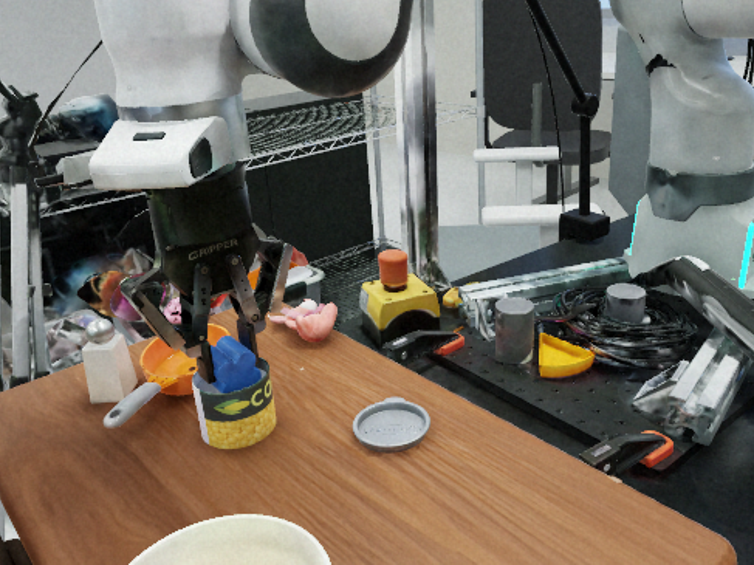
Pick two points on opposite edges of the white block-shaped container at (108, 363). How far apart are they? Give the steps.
True size: about 8.3 cm
Edge pixels: (100, 319), (116, 402)
Size in the image = sqrt((116 - 100)^2 + (402 - 319)^2) = 85 px
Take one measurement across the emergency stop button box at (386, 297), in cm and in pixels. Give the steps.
True size: about 8.9 cm
Edge pixels: (361, 304), (428, 286)
Size in the image = sqrt((428 - 361)^2 + (304 - 286)^2) = 69 px
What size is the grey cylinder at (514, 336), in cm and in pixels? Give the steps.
True size: about 7.2 cm
Edge pixels: (514, 297), (514, 363)
Size in the image = 363 - 297 = 66 px
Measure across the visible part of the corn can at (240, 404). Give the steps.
True size: about 6.2 cm
Edge pixels: (198, 413), (273, 398)
Size in the image = sqrt((273 - 198)^2 + (413 - 398)^2) = 76 px
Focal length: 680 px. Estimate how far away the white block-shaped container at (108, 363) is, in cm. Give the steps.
Distance = focal length * true size / size in the image = 680 * 8.3 / 85 = 66.4 cm
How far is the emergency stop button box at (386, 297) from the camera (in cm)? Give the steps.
Distance = focal length * true size / size in the image = 680 * 8.9 / 69 = 87.7 cm
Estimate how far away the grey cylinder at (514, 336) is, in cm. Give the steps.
Distance = focal length * true size / size in the image = 680 * 7.2 / 66 = 74.2 cm
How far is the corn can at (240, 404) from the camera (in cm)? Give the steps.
Distance = focal length * true size / size in the image = 680 * 6.2 / 76 = 55.5 cm
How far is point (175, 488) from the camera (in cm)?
53.2
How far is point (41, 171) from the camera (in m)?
0.52
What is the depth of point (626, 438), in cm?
56.4
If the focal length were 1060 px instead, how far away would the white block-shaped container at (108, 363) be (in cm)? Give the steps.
Distance = focal length * true size / size in the image = 1060 * 8.3 / 85 = 103.5 cm
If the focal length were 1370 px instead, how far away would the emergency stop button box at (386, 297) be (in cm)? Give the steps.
Distance = focal length * true size / size in the image = 1370 * 8.9 / 69 = 176.7 cm
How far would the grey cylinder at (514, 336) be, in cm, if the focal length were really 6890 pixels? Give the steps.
Distance = focal length * true size / size in the image = 6890 * 7.2 / 66 = 751.6 cm
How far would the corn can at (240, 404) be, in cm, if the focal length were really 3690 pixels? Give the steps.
Distance = focal length * true size / size in the image = 3690 * 6.2 / 76 = 301.0 cm
